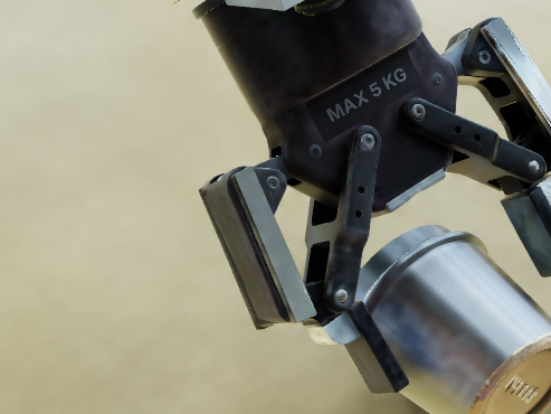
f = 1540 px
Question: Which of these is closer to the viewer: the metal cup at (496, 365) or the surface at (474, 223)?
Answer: metal cup at (496, 365)

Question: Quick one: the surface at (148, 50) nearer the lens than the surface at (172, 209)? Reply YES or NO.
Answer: NO

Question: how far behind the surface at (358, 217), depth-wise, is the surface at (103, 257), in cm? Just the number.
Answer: 16.0

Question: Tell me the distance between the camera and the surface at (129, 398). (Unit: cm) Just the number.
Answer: 65.8

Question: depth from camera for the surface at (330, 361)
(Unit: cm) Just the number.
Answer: 66.2

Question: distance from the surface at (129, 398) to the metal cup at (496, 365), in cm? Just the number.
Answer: 16.9

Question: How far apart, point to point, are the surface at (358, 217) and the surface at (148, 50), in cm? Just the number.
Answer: 32.9

